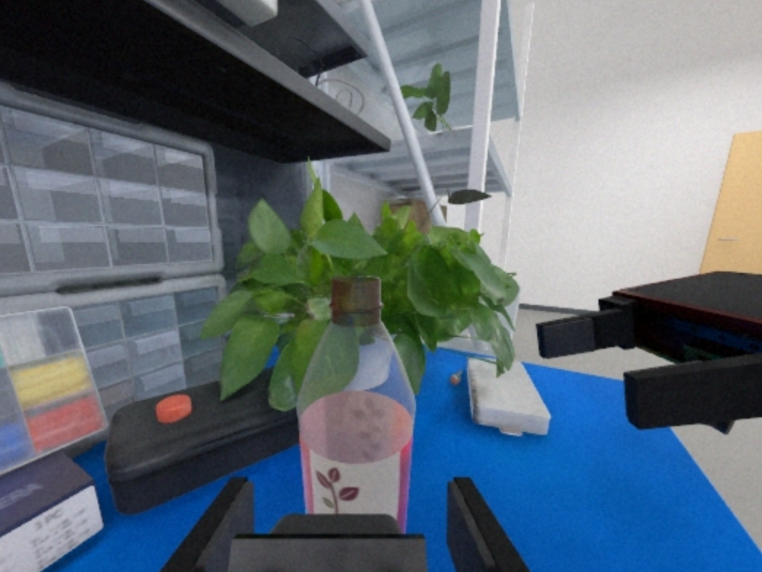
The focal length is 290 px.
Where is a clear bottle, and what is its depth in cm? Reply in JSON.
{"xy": [343, 404], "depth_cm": 13.3}
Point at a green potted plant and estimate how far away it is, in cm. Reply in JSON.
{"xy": [419, 291], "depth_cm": 30.1}
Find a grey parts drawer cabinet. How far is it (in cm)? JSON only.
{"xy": [31, 180], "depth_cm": 27.2}
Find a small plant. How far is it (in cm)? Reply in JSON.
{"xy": [443, 97], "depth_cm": 81.2}
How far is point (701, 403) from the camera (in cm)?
13.9
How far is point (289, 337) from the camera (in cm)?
34.7
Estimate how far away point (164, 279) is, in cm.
39.0
